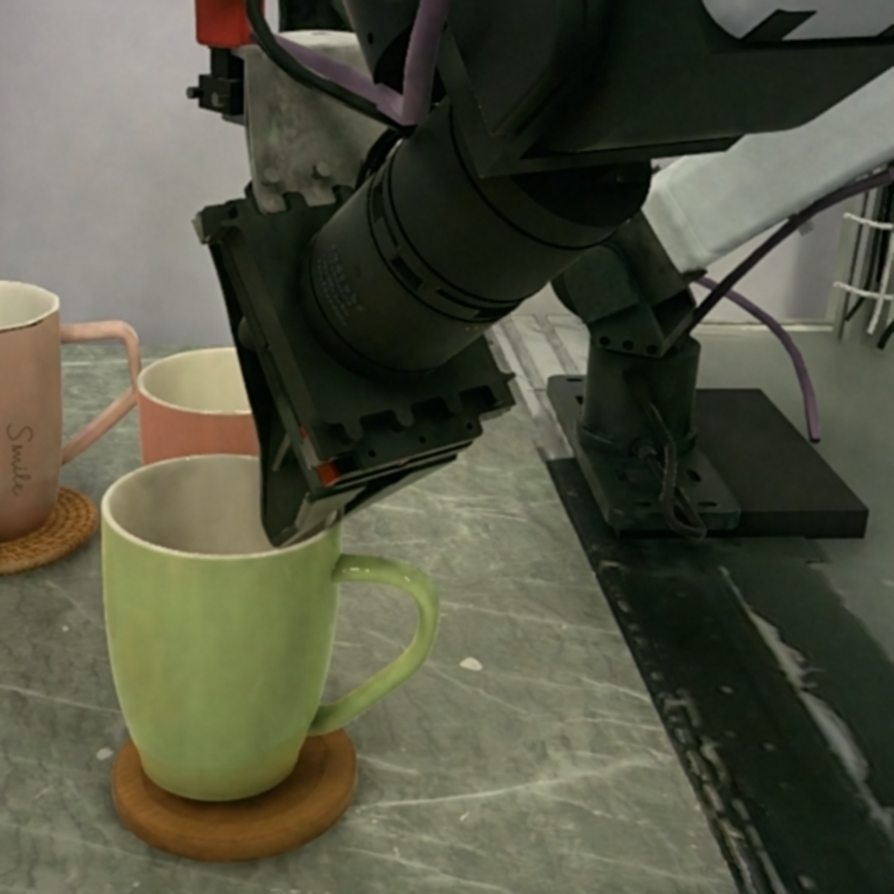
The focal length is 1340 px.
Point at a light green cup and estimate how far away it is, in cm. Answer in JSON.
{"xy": [190, 680], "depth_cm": 44.0}
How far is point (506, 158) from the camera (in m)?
0.31
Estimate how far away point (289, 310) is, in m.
0.41
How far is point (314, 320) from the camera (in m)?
0.41
